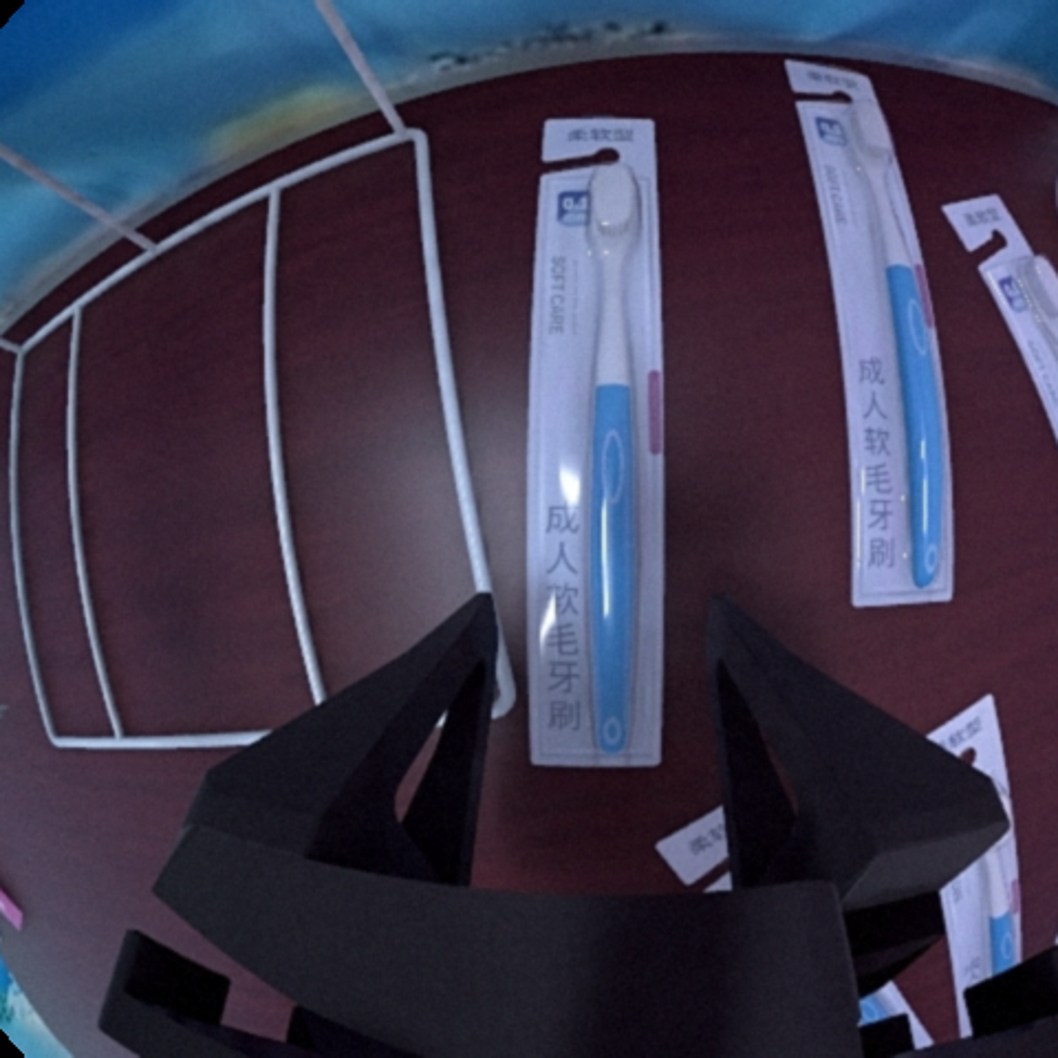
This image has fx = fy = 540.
Question: To pick up the blue toothbrush packet at (594, 267), how wide is it across? Report lengths in centimetres.
Answer: 3.9 centimeters

Question: distance camera the blue toothbrush packet at (594, 267)
Report lengths in centimetres.
Answer: 15.7 centimeters

